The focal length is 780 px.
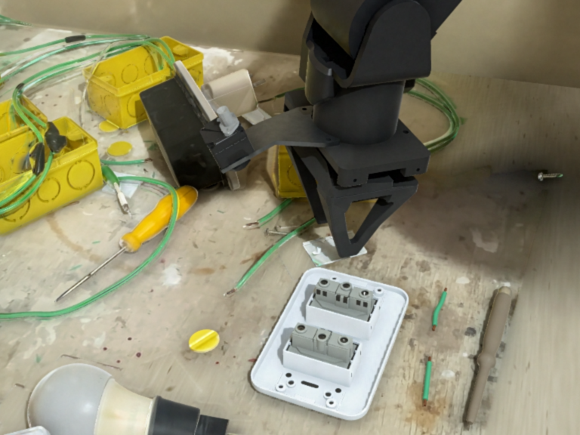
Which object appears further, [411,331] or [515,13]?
[515,13]

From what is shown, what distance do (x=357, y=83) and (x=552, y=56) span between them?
378 mm

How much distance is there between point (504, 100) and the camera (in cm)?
76.6

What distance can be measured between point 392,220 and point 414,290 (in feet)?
0.26

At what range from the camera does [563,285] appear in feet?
1.88

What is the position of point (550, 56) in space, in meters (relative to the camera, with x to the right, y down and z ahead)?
(0.252, -0.156, 0.769)

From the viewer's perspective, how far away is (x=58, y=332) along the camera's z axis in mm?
546

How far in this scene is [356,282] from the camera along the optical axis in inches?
22.37

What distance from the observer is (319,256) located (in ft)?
1.96

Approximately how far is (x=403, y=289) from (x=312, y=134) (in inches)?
5.63

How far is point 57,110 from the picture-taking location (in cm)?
77.0

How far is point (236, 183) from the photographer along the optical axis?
657 mm

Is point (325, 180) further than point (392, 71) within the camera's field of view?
Yes

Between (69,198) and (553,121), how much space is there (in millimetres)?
446

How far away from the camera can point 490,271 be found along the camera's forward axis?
0.59 metres

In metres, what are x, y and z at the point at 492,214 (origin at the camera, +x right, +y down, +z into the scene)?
(0.162, -0.002, 0.636)

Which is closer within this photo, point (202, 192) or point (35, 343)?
point (35, 343)
